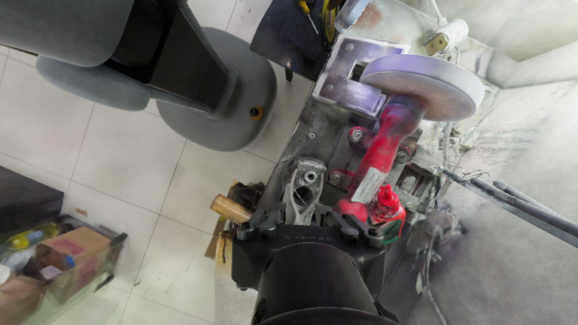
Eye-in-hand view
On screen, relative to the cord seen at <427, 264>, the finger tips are higher.
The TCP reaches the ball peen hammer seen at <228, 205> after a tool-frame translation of 0.12 m left, 0.03 m down and 0.09 m forward.
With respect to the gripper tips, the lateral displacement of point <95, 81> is 0.31 m left.
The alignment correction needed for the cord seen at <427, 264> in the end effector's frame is 0.19 m right and 0.10 m down.
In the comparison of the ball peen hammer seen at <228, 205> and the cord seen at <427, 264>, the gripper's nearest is the ball peen hammer.
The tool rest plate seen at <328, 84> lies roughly 0.19 m from the fingertips.
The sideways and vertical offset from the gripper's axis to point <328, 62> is 0.05 m right and 0.20 m up.
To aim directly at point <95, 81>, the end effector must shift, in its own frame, up.
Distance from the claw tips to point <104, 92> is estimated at 0.35 m.
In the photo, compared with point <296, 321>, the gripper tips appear higher.
